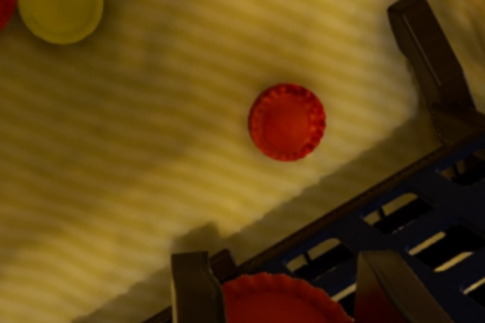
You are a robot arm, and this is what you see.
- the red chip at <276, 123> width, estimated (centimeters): 3.2
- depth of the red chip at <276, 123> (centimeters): 36.9
